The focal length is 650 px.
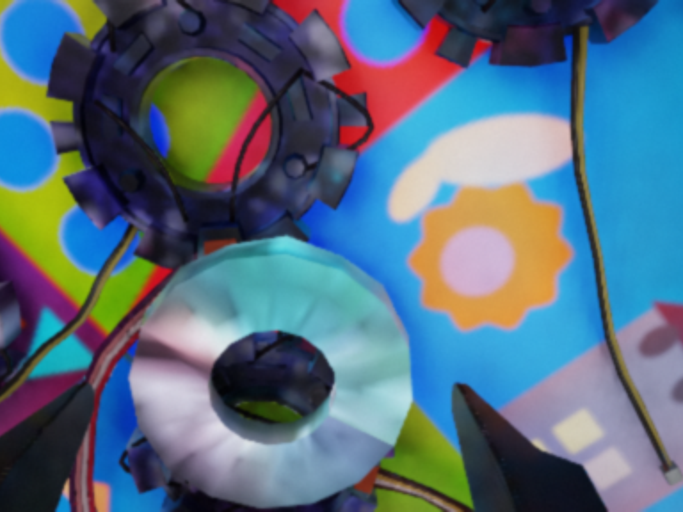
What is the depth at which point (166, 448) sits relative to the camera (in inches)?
5.47

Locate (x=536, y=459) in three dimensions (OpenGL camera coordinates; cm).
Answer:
(3.0, -3.2, -10.3)

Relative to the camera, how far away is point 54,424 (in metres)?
0.114

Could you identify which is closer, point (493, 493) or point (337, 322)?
point (493, 493)

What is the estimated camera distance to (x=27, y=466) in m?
0.103

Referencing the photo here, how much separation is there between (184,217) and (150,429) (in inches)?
1.80

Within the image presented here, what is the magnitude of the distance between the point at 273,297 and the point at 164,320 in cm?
2.2

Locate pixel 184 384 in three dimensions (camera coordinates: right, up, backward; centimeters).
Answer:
(-3.3, -2.7, -13.5)

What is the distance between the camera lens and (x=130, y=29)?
13.0 centimetres

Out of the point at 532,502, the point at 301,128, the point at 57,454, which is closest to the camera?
the point at 532,502

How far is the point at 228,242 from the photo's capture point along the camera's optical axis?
13.8 centimetres

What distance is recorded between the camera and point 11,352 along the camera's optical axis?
154 millimetres

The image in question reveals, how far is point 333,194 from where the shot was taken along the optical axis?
0.136 metres

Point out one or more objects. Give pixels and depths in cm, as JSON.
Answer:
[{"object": "silvery-white ring", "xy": [187, 322], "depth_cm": 13.1}]

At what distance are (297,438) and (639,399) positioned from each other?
0.271 feet

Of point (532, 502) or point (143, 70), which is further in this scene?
point (143, 70)

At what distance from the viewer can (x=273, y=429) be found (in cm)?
14.7

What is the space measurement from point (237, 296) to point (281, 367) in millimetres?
29
